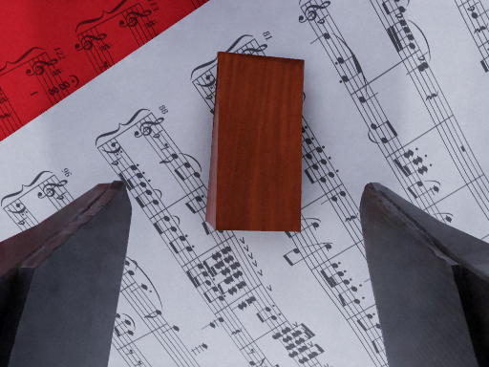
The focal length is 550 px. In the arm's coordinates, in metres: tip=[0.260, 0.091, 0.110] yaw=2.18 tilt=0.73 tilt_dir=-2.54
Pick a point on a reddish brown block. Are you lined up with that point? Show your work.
Reddish brown block: at (244, 152)
Where the gripper would land if lowered straight down: (239, 151)
Gap right in the picture: about 0.001 m
Gap up in the picture: about 0.000 m
Picture right, in the arm's axes = (cos(yaw), sin(yaw)) = (cos(2.18), sin(2.18)) = (-0.572, 0.820)
Picture up, in the arm's axes = (-sin(yaw), cos(yaw)) = (-0.820, -0.572)
Move = gap right * picture right + gap up * picture up = 0.001 * (-0.572, 0.820) + 0.000 * (-0.820, -0.572) = (-0.001, 0.001) m
Goal = tip + move = (0.260, 0.091) + (-0.001, 0.001) = (0.259, 0.092) m
Distance to move = sqrt((-0.001)^2 + 0.001^2) = 0.001 m
Lined up (within 0.02 m)? 0.001 < 0.02, so yes
